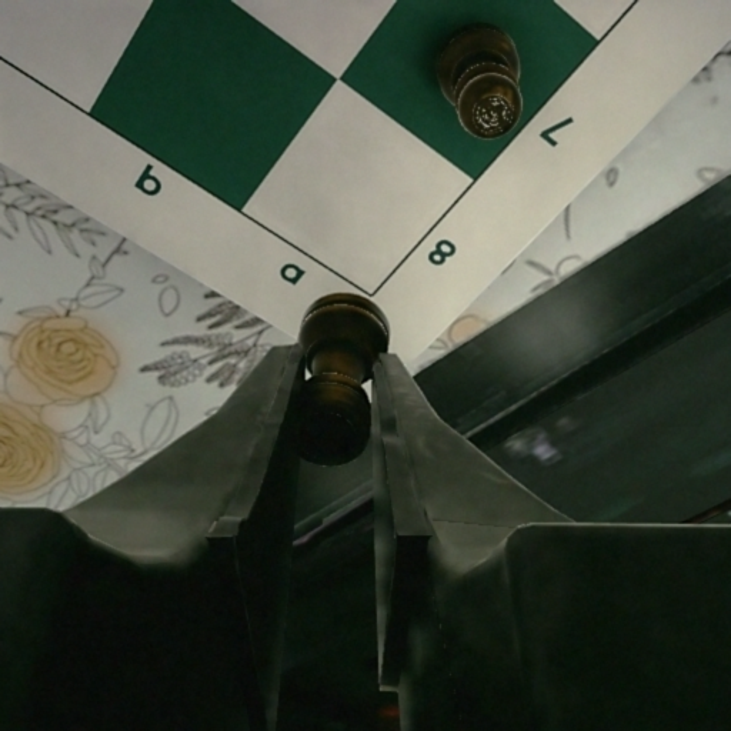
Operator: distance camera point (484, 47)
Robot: 15.9 centimetres.
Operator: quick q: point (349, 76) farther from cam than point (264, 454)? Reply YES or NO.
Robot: YES.
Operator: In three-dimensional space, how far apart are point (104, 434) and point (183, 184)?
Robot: 8.2 centimetres.
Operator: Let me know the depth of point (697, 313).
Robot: 21.4 centimetres.
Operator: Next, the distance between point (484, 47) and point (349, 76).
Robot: 2.9 centimetres.
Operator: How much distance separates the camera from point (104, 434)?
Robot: 23.5 centimetres.
